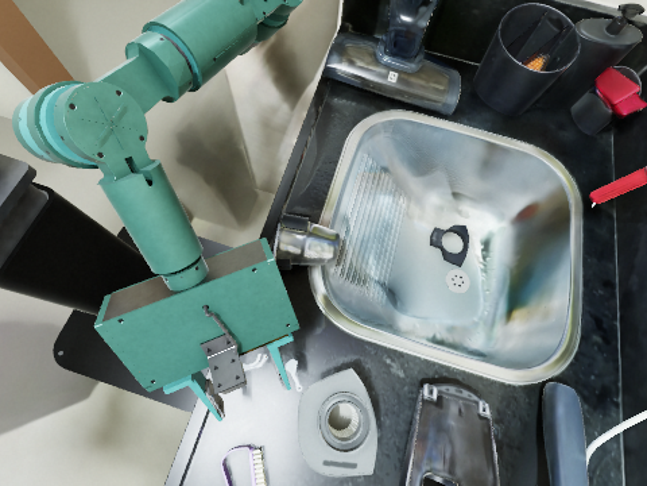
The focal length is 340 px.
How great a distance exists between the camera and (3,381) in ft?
4.14

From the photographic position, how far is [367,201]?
66.7 cm

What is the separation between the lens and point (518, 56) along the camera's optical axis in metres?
0.66

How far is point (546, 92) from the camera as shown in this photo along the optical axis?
655mm

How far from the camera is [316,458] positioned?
37.5 cm

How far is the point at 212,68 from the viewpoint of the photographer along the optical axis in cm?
30.6

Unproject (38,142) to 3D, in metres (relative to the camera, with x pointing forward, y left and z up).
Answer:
(0.235, 0.192, 0.068)

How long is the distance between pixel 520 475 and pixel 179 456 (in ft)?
1.47

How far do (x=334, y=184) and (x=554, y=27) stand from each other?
467 millimetres

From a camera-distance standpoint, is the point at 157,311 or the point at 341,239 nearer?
the point at 157,311

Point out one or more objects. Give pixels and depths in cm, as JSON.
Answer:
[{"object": "dark stick vacuum", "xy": [423, 77], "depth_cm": 63.9}, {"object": "black caddy", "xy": [503, 56], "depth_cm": 59.4}, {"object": "purple brush", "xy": [254, 461], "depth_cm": 43.4}, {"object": "grey plate", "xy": [457, 259], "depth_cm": 76.4}, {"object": "translucent dark dust container", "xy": [449, 416], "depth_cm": 42.5}, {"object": "black soap dispenser", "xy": [607, 51], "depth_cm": 56.4}]

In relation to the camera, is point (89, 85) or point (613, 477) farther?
point (613, 477)

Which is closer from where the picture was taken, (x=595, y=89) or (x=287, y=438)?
(x=287, y=438)

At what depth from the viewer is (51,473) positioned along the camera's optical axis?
3.850 feet

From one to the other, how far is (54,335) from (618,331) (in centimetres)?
169.8

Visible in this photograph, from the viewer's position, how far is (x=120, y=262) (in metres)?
0.65

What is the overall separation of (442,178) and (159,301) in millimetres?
678

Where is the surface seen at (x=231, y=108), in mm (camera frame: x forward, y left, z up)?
(1747, 465, 679)
